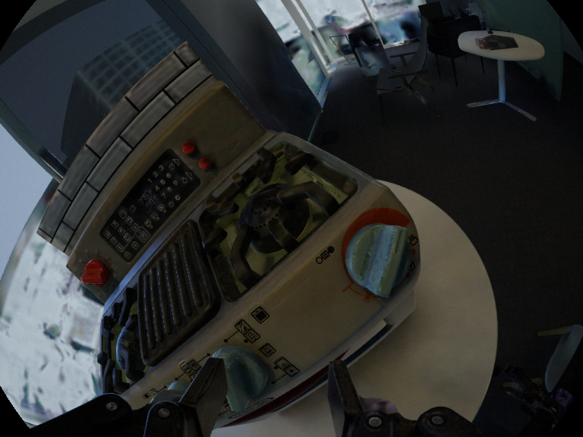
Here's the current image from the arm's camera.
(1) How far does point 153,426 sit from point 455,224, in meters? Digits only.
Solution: 0.568
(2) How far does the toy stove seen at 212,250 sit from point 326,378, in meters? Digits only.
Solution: 0.308
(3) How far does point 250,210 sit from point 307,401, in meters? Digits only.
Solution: 0.431
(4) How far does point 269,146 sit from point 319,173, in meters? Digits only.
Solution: 0.084
